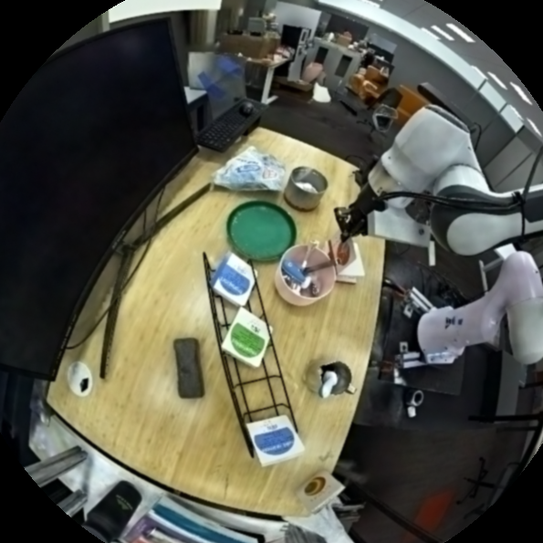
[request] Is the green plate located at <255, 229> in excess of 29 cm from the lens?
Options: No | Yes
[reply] Yes
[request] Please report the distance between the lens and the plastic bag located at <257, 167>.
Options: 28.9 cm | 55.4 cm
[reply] 55.4 cm
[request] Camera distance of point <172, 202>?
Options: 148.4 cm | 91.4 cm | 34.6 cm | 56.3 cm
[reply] 56.3 cm
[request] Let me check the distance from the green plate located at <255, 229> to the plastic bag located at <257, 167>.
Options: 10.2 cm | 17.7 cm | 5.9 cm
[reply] 17.7 cm
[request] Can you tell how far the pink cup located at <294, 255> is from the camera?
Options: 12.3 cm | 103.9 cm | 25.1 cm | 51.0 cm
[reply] 51.0 cm
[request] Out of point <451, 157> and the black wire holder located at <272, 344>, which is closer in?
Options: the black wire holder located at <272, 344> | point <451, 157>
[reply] point <451, 157>
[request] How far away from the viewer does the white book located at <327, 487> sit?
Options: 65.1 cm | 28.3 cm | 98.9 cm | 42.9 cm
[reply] 28.3 cm
